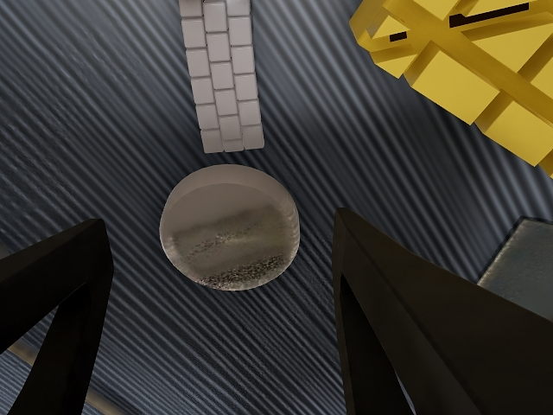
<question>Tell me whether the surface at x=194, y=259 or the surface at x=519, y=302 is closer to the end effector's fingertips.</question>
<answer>The surface at x=194, y=259 is nearer.</answer>
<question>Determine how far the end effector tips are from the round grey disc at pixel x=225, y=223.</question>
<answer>Distance is 5 millimetres.</answer>
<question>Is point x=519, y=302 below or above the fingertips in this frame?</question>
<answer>Point x=519, y=302 appears below the fingertips in the frame.</answer>
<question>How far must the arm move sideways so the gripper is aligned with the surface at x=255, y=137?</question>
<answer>8 millimetres to the right or so.</answer>
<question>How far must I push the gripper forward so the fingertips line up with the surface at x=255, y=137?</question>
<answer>Looks like 10 millimetres.</answer>
